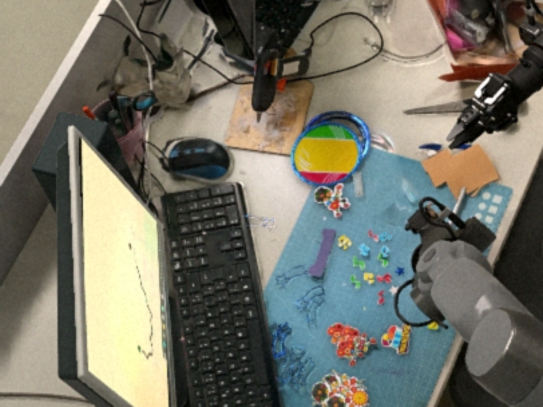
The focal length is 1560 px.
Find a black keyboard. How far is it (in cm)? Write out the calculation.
Position in the image: (206, 268)
Opposite edges: (179, 324), (265, 309)
Size in pixels = sqrt((265 - 179)**2 + (324 - 309)**2) = 87 px
Real size ~ 12.9 cm
Distance from the camera = focal length * real size / size in pixels = 1560 * 12.9 / 87 = 231.3 cm
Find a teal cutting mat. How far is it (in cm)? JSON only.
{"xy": [411, 387], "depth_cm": 226.8}
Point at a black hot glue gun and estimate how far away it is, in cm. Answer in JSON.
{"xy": [269, 70], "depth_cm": 247.5}
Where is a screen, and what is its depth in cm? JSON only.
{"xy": [137, 347], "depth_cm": 211.1}
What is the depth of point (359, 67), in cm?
255.2
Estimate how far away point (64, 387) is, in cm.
230.7
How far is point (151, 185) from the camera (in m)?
2.47
